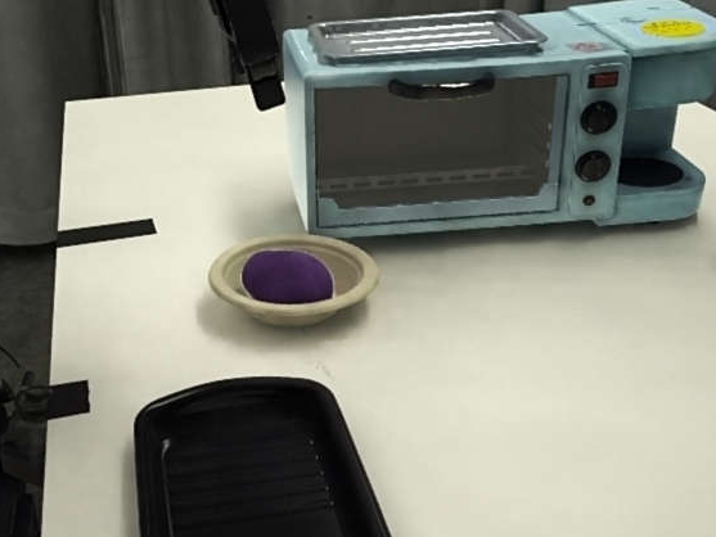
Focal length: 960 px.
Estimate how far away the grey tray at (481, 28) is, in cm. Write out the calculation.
True span ≈ 22.6 cm
Edges: (316, 45), (537, 28)
Span in the image = √((537 − 316)² + (45 − 28)²) = 222 px
Distance = focal length × true span ÷ span in the image = 960 × 22.6 ÷ 222 = 97.7 cm
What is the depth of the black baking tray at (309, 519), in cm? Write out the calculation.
True span ≈ 15.3 cm
Edges: (138, 516), (373, 493)
Span in the image = √((373 − 138)² + (516 − 493)²) = 236 px
Distance = focal length × true span ÷ span in the image = 960 × 15.3 ÷ 236 = 62.2 cm
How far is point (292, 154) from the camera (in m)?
1.07
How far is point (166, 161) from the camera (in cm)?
129.0
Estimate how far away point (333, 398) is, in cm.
72.5
